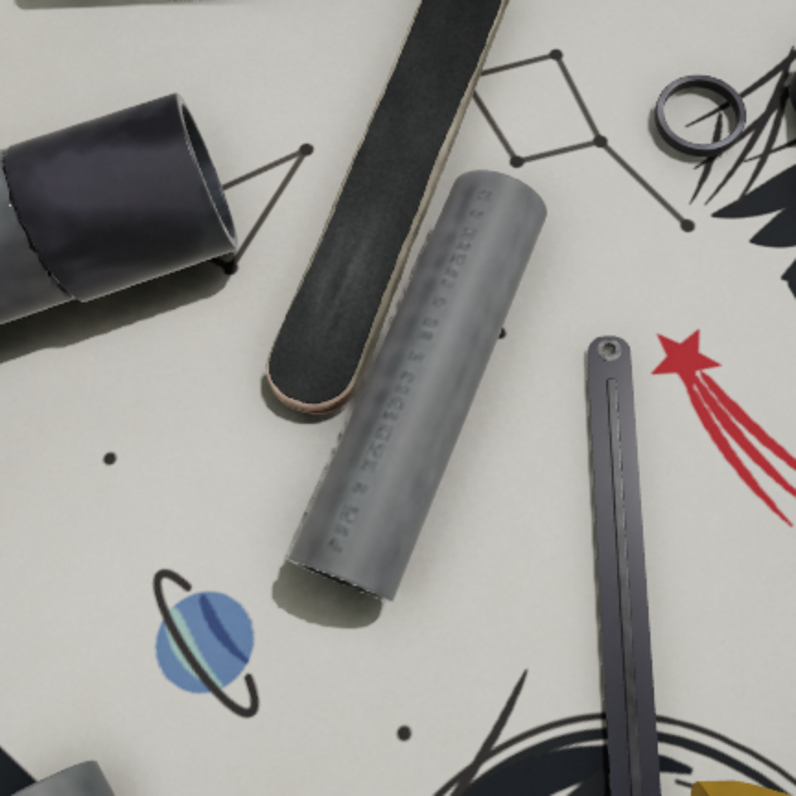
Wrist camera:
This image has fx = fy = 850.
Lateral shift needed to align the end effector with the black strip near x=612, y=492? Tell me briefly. About 35 millimeters right.
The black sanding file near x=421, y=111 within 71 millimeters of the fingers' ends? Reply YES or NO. NO
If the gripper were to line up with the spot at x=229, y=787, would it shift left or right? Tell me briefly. My answer: left.
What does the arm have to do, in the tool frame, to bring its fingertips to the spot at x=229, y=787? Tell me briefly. Shift 42 millimeters left, 52 millimeters down and 61 millimeters forward.
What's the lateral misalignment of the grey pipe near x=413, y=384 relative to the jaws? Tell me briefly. Best guess: 6 millimeters left.
